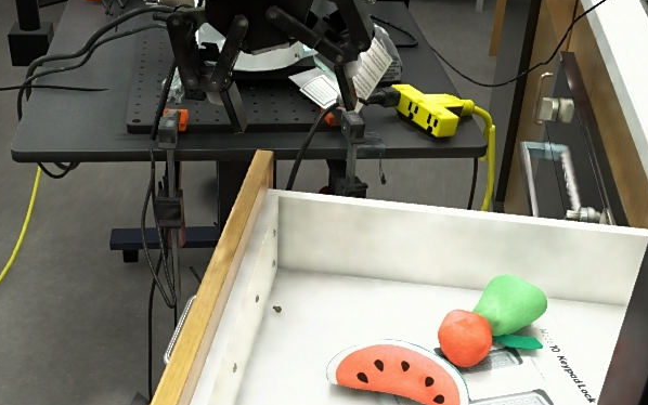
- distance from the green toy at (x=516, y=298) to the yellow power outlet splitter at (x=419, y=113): 14.0 inches
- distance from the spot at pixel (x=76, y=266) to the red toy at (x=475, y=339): 62.4 inches
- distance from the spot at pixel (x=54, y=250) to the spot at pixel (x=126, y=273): 8.6 inches
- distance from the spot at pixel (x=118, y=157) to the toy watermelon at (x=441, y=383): 20.4 inches
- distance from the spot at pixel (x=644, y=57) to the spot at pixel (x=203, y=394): 30.5 inches
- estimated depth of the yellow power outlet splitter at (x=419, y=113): 44.7 inches
